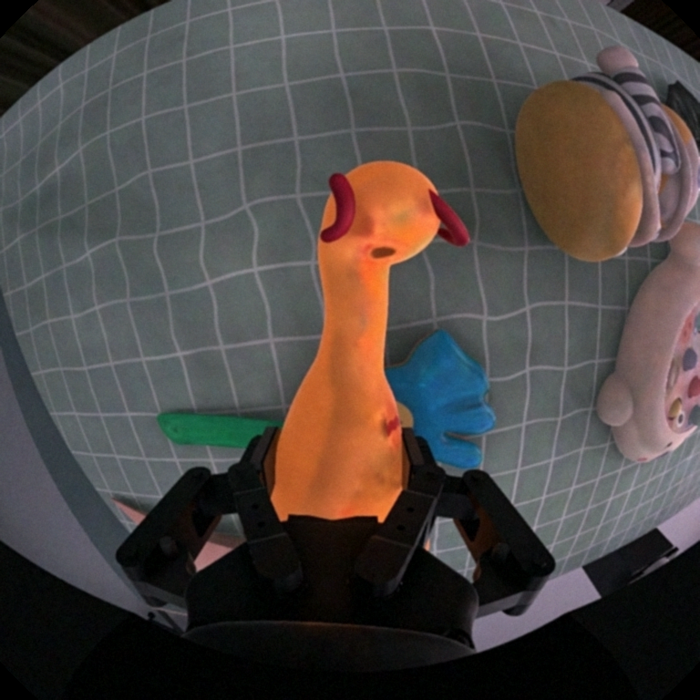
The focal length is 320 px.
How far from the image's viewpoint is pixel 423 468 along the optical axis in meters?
0.12

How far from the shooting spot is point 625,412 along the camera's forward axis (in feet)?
0.69

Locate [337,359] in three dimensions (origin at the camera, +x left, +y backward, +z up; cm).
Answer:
(0.5, -13.6, -0.4)

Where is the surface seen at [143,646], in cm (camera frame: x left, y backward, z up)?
(1.2, -1.0, -1.8)

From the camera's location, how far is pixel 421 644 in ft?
0.12

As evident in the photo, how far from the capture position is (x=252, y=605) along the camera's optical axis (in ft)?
0.21

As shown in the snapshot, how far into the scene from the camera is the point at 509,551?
0.256 feet

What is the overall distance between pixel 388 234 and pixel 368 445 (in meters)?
0.09

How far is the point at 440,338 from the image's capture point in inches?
8.10

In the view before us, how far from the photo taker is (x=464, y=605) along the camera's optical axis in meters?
0.06

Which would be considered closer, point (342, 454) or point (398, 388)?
point (342, 454)

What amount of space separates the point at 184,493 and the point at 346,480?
67 mm

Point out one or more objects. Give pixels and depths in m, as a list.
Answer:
- orange rubber chicken [384,228]: 0.115 m
- plush toy [610,148]: 0.101 m

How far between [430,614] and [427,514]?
0.115 feet

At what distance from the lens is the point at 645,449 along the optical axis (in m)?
0.22

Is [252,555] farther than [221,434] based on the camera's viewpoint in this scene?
No

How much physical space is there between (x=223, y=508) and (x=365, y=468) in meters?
0.06

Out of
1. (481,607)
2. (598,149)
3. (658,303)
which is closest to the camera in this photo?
(481,607)
